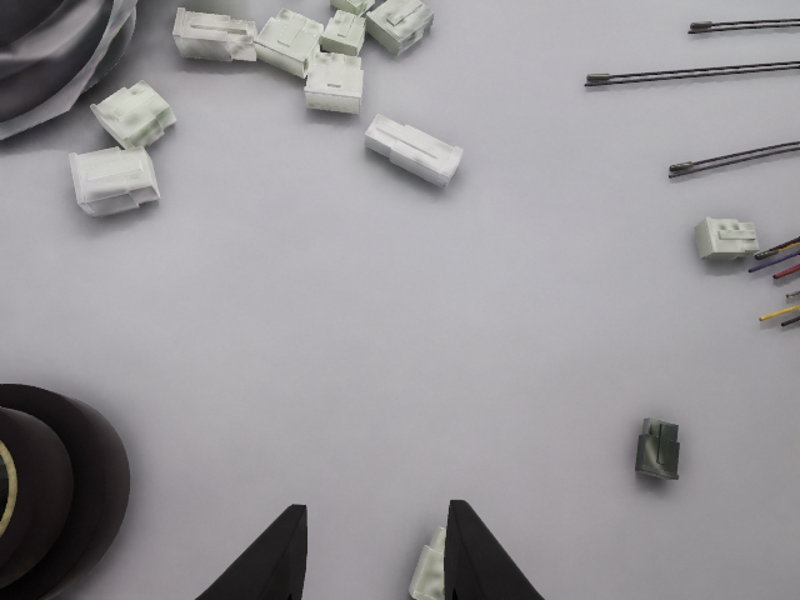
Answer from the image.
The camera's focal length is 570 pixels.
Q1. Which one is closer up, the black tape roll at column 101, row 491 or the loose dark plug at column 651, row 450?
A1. black tape roll

